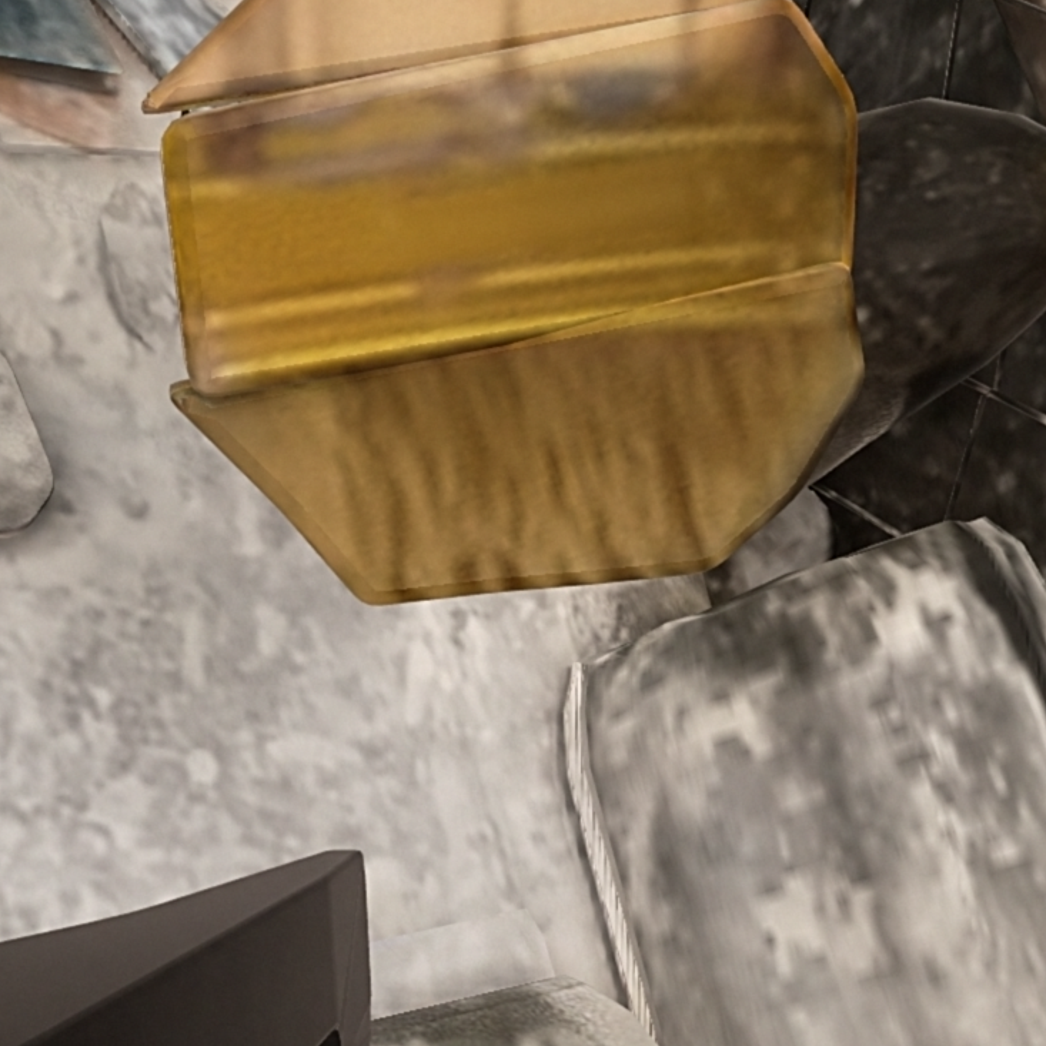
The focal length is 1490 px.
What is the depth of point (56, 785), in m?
0.339
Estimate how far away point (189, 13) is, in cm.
43.6
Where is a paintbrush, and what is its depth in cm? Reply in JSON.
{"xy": [407, 184], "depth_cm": 20.0}
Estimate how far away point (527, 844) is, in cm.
41.6
